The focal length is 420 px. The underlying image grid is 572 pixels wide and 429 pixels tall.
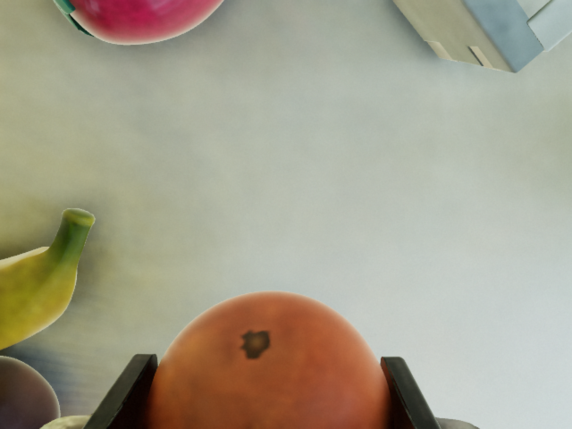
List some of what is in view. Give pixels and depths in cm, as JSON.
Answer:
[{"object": "yellow banana", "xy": [29, 298], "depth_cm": 14.9}]

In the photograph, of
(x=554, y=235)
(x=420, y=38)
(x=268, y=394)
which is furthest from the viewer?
(x=554, y=235)

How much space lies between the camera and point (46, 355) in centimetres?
20.0

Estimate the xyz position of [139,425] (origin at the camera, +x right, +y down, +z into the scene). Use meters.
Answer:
(-0.040, 0.058, 0.115)

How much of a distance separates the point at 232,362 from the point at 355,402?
31mm

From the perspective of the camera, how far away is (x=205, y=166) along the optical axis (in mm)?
162

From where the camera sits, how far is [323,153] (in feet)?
0.524

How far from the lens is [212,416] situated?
0.094 m

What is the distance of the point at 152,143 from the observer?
158 mm

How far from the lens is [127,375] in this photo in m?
0.115

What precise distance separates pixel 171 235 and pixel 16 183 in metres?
0.062

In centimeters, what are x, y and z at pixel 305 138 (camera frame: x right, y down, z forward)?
(0.7, -2.9, 15.7)

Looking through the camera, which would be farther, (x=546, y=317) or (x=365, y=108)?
(x=546, y=317)

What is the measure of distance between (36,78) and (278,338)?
0.124 metres

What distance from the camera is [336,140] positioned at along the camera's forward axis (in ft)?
0.517

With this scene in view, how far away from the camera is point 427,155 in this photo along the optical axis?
0.160 metres

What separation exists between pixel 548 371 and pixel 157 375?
0.190m

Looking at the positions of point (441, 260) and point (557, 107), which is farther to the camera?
point (441, 260)
